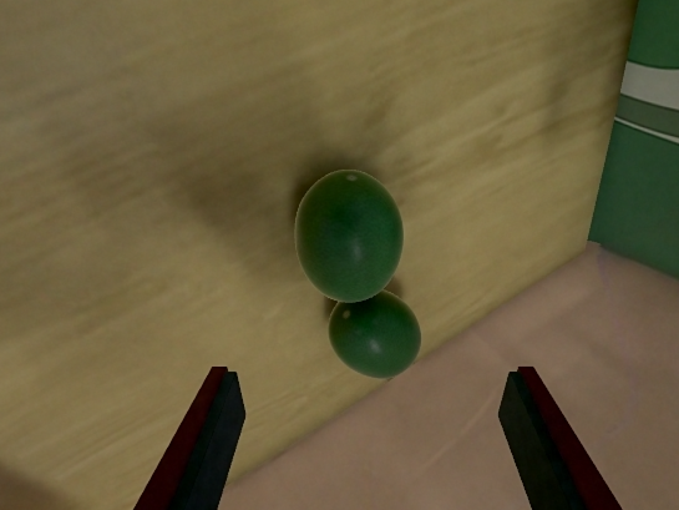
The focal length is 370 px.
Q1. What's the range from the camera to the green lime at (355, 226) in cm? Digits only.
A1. 16.4

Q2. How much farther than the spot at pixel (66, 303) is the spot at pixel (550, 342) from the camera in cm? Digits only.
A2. 13.7

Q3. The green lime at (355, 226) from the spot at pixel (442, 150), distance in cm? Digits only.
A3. 10.0

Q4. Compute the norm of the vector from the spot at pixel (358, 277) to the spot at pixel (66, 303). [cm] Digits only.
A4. 13.7

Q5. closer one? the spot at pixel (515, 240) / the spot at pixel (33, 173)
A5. spot at pixel (33, 173)

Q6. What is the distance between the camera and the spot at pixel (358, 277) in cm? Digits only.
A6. 17.4

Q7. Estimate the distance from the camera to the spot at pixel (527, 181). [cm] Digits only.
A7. 27.8

